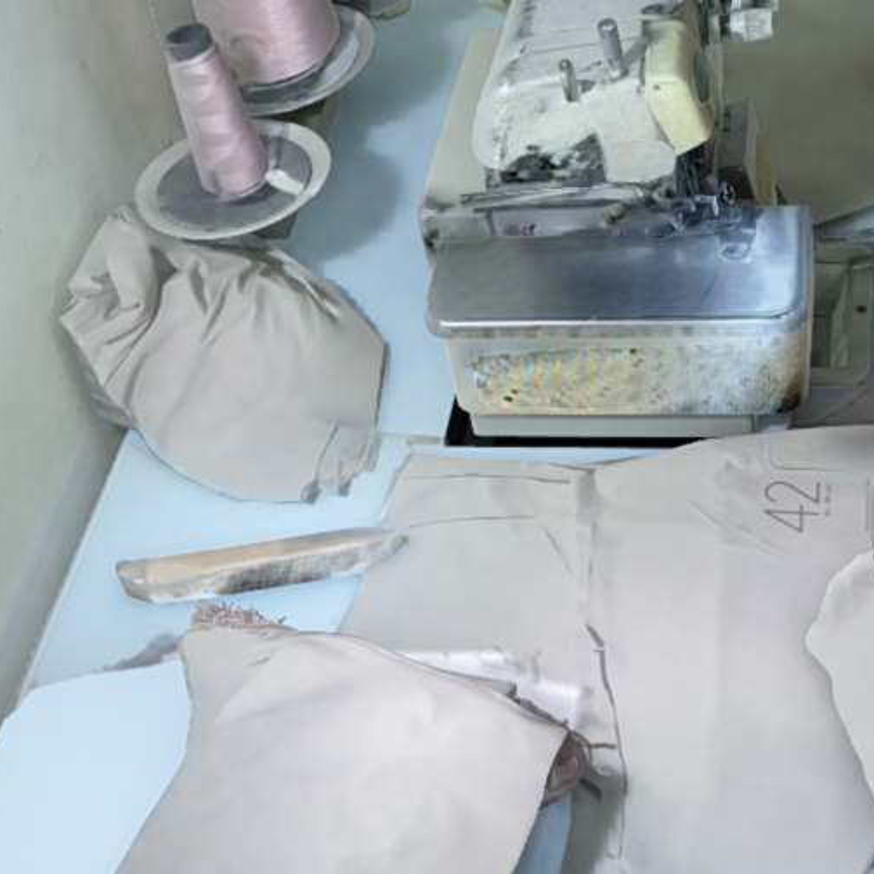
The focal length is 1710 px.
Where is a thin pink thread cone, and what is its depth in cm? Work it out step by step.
Pixel: (231, 141)
Edge pixels: (191, 22), (241, 193)
Apparent size = sqrt((241 - 191)^2 + (193 - 22)^2) = 178 px
True size: about 11.1 cm
Distance from the camera = focal length * true size / apparent size = 1710 * 11.1 / 178 = 106.6 cm
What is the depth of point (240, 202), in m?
1.111
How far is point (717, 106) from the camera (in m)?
1.086
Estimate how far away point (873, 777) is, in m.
0.826
